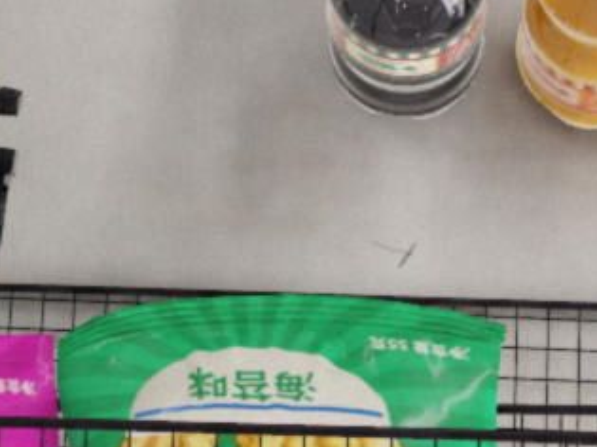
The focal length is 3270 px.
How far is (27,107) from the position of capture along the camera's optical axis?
1330 millimetres

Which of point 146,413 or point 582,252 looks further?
point 582,252

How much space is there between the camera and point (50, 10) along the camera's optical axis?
1.342m

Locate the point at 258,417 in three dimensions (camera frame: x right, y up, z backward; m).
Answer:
(-0.013, -0.062, -1.042)

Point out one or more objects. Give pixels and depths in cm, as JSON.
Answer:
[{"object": "cola bottle", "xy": [408, 40], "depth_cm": 122.1}]

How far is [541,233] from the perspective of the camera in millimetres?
1309

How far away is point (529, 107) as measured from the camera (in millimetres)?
1324

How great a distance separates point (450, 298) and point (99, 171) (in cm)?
15.1

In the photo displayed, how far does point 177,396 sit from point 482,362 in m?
0.098

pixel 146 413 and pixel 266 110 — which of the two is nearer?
pixel 146 413

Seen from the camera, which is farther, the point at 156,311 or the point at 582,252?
the point at 582,252

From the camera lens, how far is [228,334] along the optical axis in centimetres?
106.7

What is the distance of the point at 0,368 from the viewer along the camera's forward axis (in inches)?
42.36

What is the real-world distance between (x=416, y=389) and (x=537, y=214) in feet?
0.904

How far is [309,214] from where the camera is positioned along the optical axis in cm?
131.4

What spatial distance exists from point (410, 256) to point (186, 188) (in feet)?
0.309

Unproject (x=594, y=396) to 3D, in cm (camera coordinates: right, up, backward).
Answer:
(11.7, -6.8, -129.0)

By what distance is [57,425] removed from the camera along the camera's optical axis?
945mm
